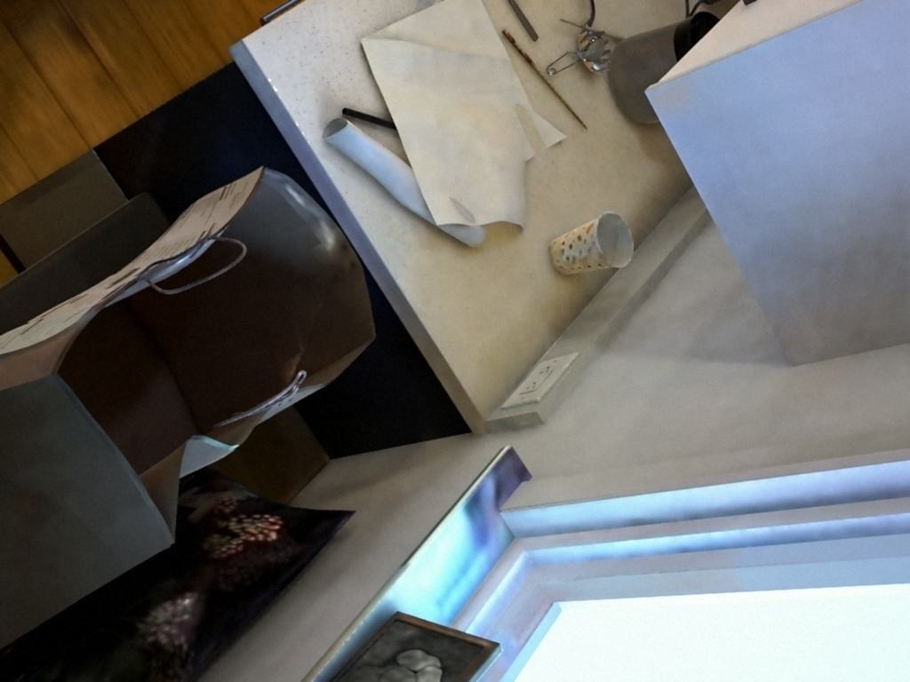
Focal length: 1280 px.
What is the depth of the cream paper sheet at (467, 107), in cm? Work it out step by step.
Physical span ≈ 36.8 cm
Opposite edges: (423, 9), (524, 231)
Apparent span = sqrt((524 - 423)^2 + (231 - 9)^2) = 244 px
Distance = focal length * physical span / apparent span = 1280 * 36.8 / 244 = 193.0 cm
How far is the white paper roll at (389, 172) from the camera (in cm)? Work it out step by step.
Physical span ≈ 28.4 cm
Opposite edges: (327, 123), (479, 243)
Apparent span = sqrt((479 - 327)^2 + (243 - 123)^2) = 194 px
Distance = focal length * physical span / apparent span = 1280 * 28.4 / 194 = 187.4 cm
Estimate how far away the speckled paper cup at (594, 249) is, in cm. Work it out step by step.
Physical span ≈ 13.2 cm
Opposite edges: (556, 271), (630, 230)
Apparent span = sqrt((630 - 556)^2 + (271 - 230)^2) = 85 px
Distance = focal length * physical span / apparent span = 1280 * 13.2 / 85 = 198.8 cm
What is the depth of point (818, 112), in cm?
131.9
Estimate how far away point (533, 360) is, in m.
1.948
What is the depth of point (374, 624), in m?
1.437
